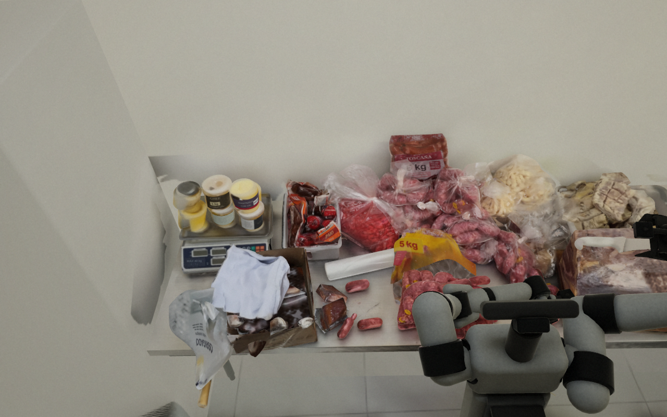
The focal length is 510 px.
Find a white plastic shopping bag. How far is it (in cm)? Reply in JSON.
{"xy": [192, 308], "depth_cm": 153.0}
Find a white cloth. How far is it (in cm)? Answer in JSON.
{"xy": [239, 280], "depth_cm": 162.8}
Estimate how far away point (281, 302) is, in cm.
162.1
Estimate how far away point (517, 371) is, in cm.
103.8
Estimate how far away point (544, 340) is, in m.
1.06
